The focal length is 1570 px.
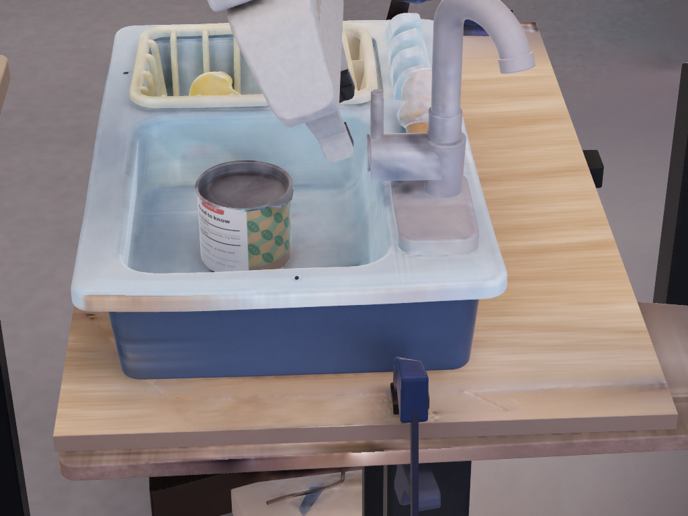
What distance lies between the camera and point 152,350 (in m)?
1.002

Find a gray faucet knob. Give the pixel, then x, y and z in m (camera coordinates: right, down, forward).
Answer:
(376, 127), at (0.021, -0.084, 1.006)

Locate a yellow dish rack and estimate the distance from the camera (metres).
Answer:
(142, 94), 1.160 metres

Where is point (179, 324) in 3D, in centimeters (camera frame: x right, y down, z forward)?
(-10.4, 4.2, 99.0)

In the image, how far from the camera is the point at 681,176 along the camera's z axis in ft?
6.600

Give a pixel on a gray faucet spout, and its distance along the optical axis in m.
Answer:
(441,93), 0.989 m

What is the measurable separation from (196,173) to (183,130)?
0.115 feet

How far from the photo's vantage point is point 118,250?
3.284ft

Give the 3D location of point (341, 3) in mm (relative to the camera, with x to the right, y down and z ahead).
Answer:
(-2, -170, 1046)

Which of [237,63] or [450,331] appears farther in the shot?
[237,63]

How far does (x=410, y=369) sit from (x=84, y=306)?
0.203 m

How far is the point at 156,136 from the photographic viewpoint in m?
1.151

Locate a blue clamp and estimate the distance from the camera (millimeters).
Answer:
(408, 390), 946 millimeters

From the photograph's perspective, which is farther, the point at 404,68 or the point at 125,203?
the point at 404,68

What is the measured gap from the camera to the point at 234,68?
1.266m

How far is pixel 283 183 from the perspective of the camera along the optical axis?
1078 mm

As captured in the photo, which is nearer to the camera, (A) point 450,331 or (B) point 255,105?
(A) point 450,331

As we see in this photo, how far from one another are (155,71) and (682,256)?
1046 mm

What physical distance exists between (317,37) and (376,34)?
38.9 centimetres

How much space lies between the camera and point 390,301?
38.04 inches

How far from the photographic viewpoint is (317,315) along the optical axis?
3.249 ft
